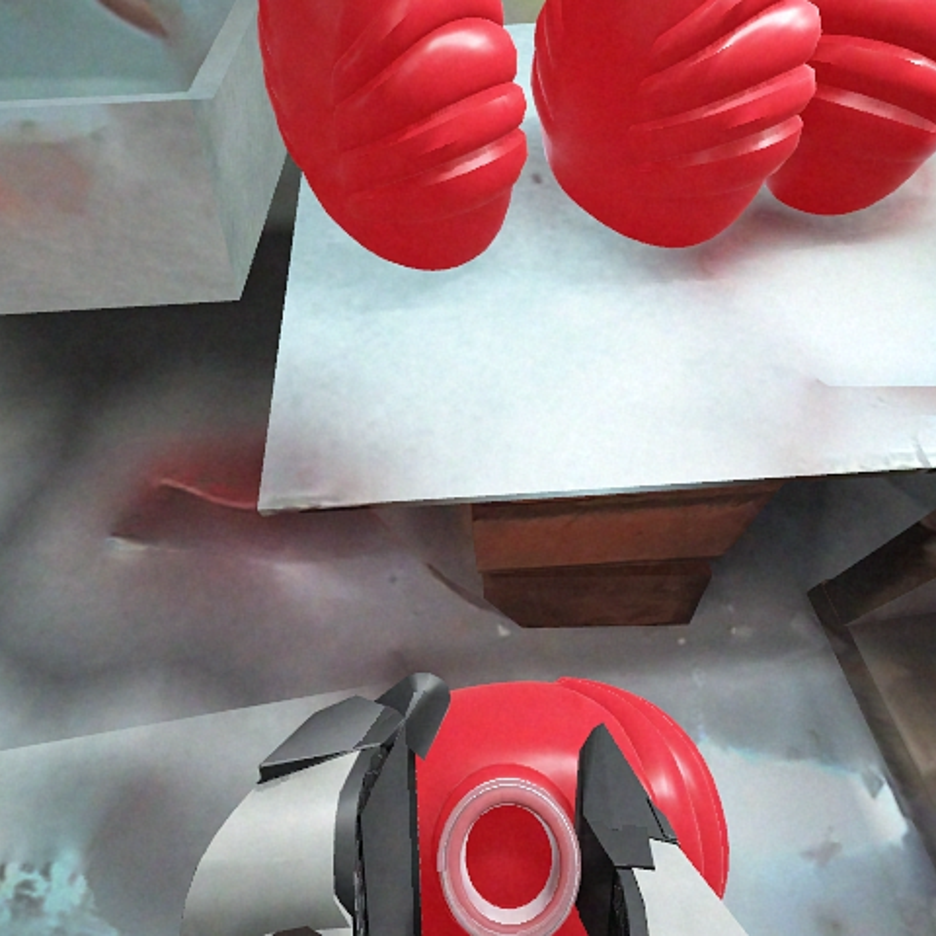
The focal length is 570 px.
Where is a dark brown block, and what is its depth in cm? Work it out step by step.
Position in the image: (675, 597)
Edge pixels: (492, 604), (703, 593)
Size in pixels = sqrt((703 - 492)**2 + (604 - 593)**2) = 211 px
True size ~ 10.3 cm
Distance = focal length * true size / size in pixels = 570 * 10.3 / 211 = 27.8 cm
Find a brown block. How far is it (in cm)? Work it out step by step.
Position in the image: (607, 515)
Edge pixels: (474, 539), (752, 521)
Size in pixels = sqrt((752 - 474)**2 + (539 - 521)**2) = 279 px
True size ~ 11.8 cm
Distance = focal length * true size / size in pixels = 570 * 11.8 / 279 = 24.1 cm
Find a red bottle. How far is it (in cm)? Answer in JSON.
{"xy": [422, 168], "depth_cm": 21.2}
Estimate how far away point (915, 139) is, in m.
0.24
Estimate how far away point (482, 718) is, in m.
0.14
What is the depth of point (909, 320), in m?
0.26
